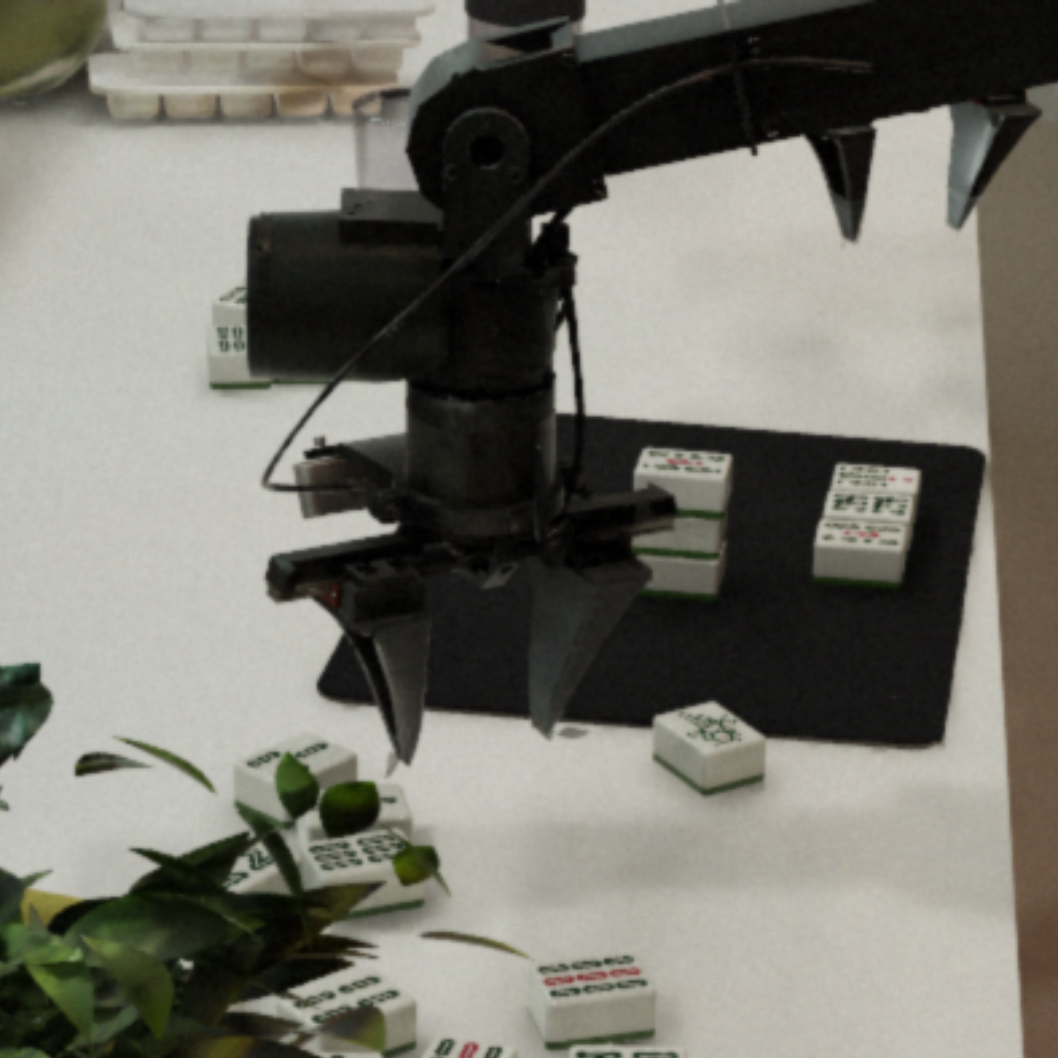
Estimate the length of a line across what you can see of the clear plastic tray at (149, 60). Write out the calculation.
Real size ≈ 18.8 cm
Edge pixels: (112, 40), (402, 53)
Apparent size = sqrt((402 - 112)^2 + (53 - 40)^2) = 290 px
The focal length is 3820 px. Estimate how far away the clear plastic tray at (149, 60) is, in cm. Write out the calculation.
Depth = focal length * real size / apparent size = 3820 * 18.8 / 290 = 247.6 cm
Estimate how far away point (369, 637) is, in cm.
149.0
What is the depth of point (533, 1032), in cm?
148.2
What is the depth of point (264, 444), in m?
2.007
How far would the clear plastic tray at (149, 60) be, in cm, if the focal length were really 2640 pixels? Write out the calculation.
Depth = focal length * real size / apparent size = 2640 * 18.8 / 290 = 171.1 cm
